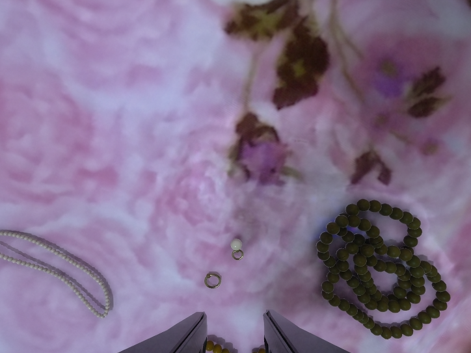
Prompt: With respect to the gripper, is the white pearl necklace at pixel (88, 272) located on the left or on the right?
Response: Pretty sure it's left.

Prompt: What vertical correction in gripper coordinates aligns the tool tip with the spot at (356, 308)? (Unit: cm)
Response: It's 2.8 cm down.

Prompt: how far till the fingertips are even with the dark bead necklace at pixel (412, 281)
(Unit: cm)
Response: 5.7 cm forward.

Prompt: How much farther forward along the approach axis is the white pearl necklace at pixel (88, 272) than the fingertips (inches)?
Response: Approximately 2.7 in.

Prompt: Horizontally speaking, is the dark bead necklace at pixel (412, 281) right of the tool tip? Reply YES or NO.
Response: YES

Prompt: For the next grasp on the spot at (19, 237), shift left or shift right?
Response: I'm going with left.

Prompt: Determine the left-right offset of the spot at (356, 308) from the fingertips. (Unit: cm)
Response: From here, 8.7 cm right.

